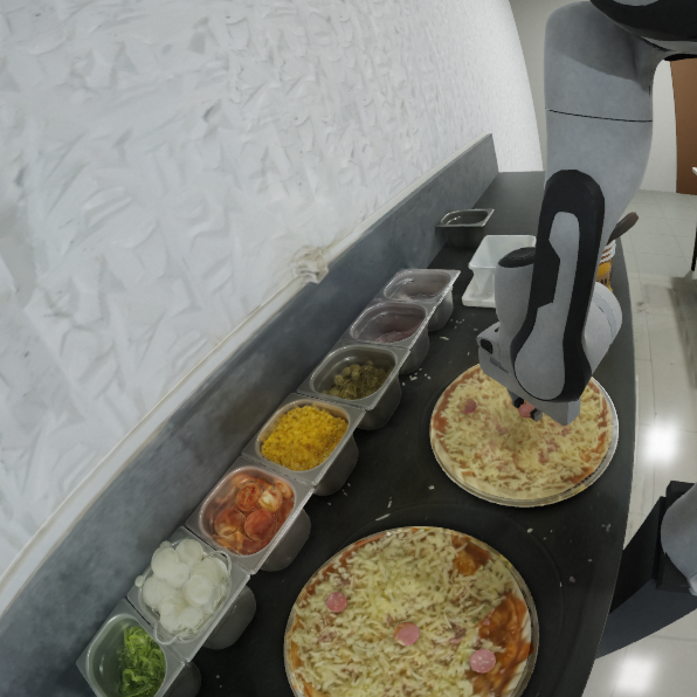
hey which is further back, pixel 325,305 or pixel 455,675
Of pixel 325,305 and pixel 455,675, the more remote from the camera is pixel 325,305.
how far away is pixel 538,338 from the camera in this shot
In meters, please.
The camera's distance to pixel 538,338 comes out to 0.35 meters.
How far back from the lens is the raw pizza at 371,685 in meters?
The camera is separated from the raw pizza at 371,685 by 0.35 meters.
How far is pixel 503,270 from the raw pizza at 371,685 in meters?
distance from pixel 503,270 to the raw pizza at 371,685 is roughly 0.56 meters
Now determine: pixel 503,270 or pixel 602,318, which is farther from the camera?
Between pixel 503,270 and pixel 602,318, the more distant from the lens is pixel 503,270.
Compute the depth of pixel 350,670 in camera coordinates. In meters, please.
From where the picture was taken, pixel 350,670 is about 0.37 meters away.
